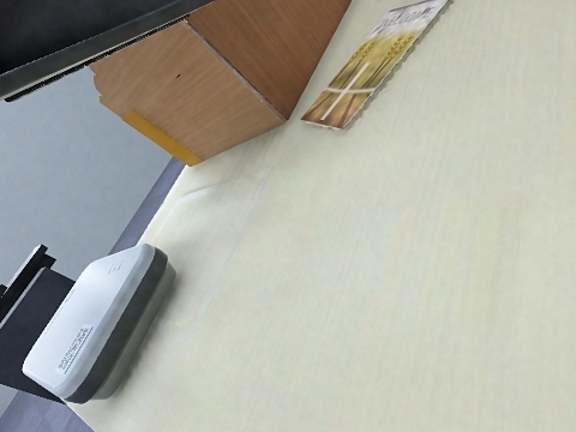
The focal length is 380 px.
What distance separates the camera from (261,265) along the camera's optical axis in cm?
16.8

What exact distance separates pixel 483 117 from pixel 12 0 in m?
0.138

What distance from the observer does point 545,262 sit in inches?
3.22

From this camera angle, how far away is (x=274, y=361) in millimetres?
126

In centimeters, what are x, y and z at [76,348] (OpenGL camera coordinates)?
(-10.8, -6.8, -19.9)

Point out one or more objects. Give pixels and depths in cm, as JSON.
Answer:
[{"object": "white rounded slab", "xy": [79, 333], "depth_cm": 21.0}, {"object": "yellow card", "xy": [361, 66], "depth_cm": 20.8}]

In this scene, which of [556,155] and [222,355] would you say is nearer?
[556,155]

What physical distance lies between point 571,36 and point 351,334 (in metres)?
0.112

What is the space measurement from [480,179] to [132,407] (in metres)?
0.174

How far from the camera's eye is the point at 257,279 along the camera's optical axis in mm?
163

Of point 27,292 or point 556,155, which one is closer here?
point 556,155

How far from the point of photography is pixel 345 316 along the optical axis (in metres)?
0.115

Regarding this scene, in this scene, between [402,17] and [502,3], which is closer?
[502,3]

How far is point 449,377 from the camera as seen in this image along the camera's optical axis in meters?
0.083

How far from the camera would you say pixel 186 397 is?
150mm

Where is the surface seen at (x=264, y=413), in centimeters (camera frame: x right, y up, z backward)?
(-0.7, -6.0, -11.6)

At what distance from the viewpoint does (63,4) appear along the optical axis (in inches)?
4.22

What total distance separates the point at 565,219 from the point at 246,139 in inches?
8.89
